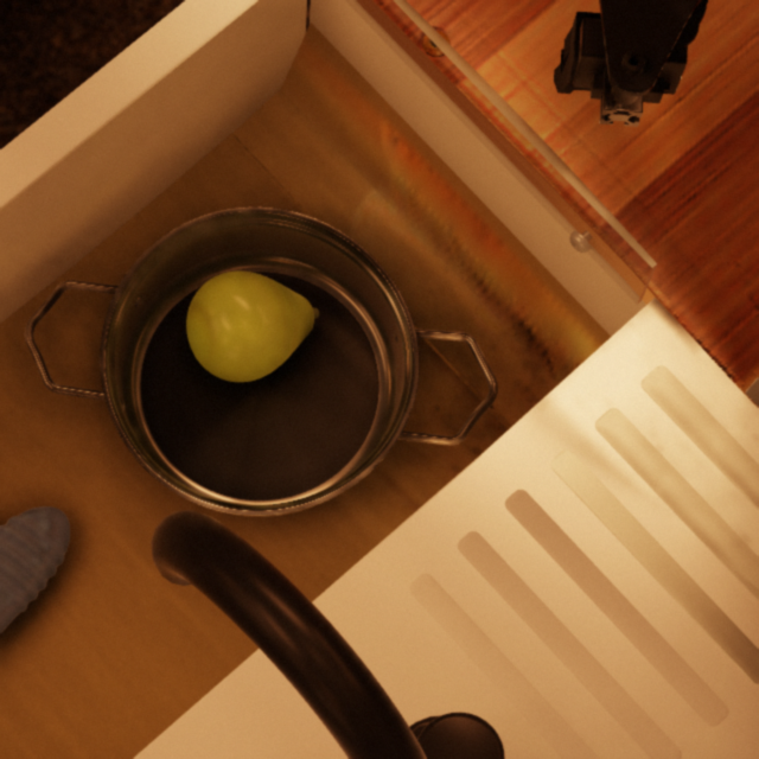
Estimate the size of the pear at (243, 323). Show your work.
Actual size ~ 3.5 cm
Edge pixels: (205, 368), (278, 282)
Size in the image = sqrt((278 - 205)**2 + (368 - 282)**2) = 113 px
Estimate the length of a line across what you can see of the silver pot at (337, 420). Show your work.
Actual size ~ 9.8 cm
Edge pixels: (161, 483), (358, 243)
Size in the image = sqrt((358 - 161)**2 + (483 - 243)**2) = 310 px
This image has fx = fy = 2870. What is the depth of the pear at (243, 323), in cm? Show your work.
Distance from the camera = focal length * actual size / size in the image = 2870 * 3.5 / 113 = 88.9 cm
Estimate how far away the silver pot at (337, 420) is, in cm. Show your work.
Distance from the camera = focal length * actual size / size in the image = 2870 * 9.8 / 310 = 90.7 cm
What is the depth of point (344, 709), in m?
0.646
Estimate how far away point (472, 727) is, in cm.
75.1
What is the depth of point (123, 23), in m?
1.404
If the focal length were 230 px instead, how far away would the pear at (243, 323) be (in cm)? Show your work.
Distance from the camera = focal length * actual size / size in the image = 230 * 3.5 / 113 = 7.1 cm
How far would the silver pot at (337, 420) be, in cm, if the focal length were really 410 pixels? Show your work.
Distance from the camera = focal length * actual size / size in the image = 410 * 9.8 / 310 = 13.0 cm
